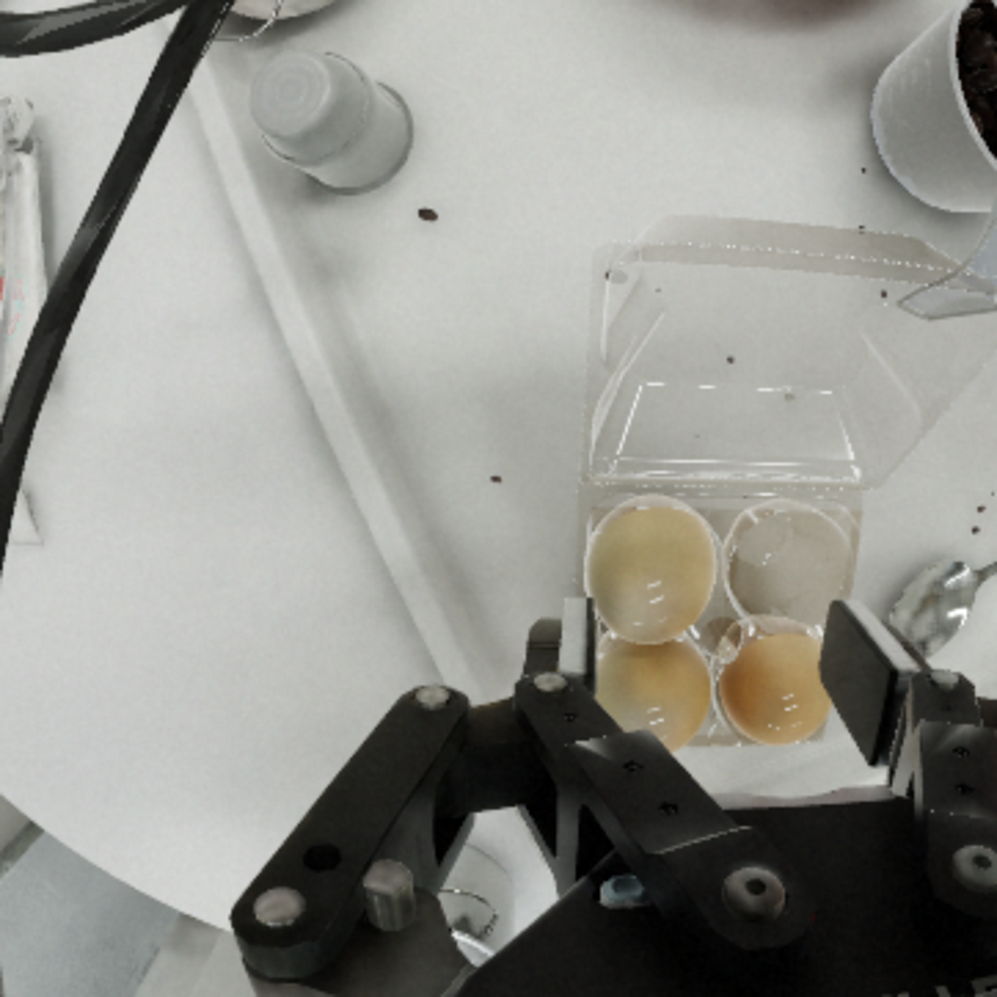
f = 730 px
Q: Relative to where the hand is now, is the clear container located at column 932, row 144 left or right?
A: Right.
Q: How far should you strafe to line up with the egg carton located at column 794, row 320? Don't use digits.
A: Three centimetres to the right.
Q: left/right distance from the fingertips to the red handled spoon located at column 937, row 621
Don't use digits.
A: Thirteen centimetres to the right.
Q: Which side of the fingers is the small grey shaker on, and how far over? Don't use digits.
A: Ten centimetres to the left.
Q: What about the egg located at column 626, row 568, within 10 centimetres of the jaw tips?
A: Yes.
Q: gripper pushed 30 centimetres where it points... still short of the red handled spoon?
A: No.
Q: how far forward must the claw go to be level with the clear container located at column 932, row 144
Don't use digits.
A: Seven centimetres.
